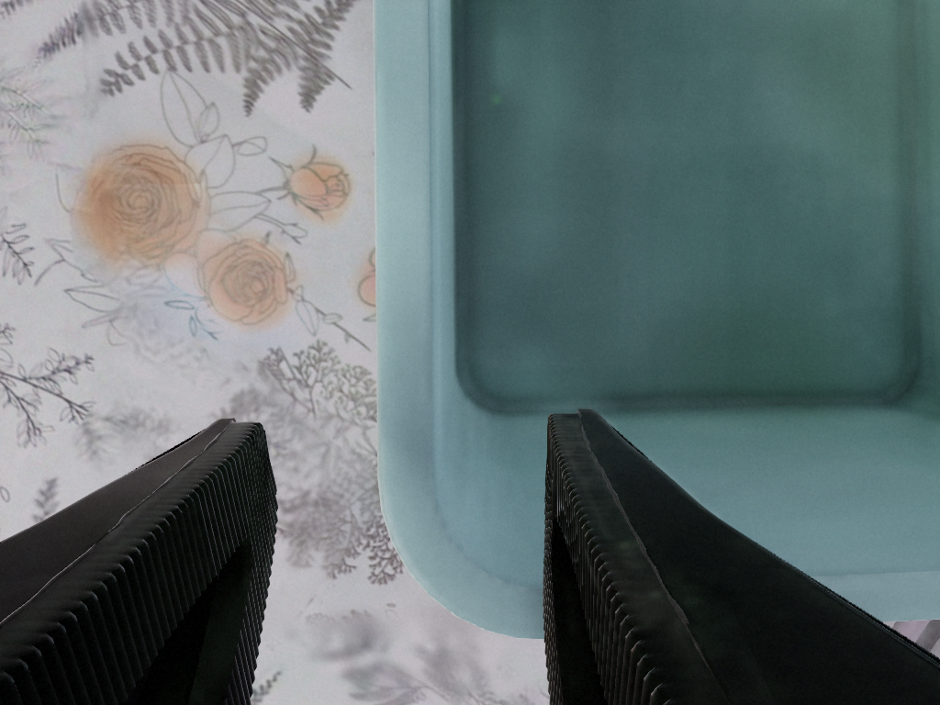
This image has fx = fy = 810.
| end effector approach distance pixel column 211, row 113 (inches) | 7 |
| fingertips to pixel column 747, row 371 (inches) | 8 |
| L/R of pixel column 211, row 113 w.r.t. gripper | left |
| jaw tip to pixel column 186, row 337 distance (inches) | 7 |
